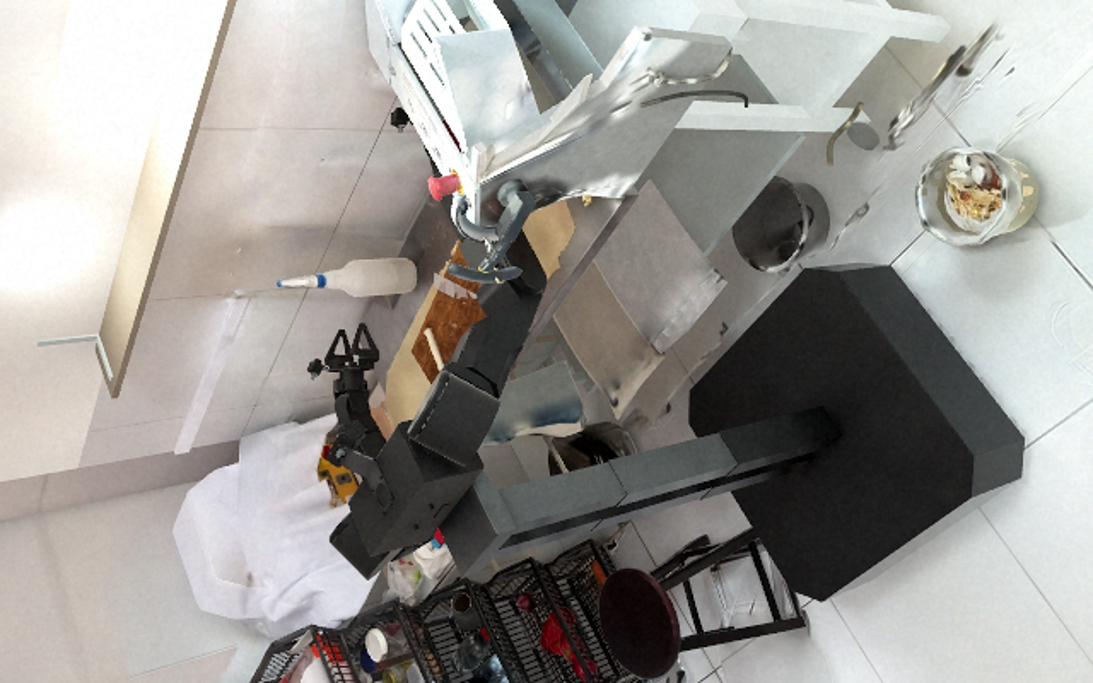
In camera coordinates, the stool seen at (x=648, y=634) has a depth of 2.53 meters.
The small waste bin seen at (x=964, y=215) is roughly 0.24 meters across.
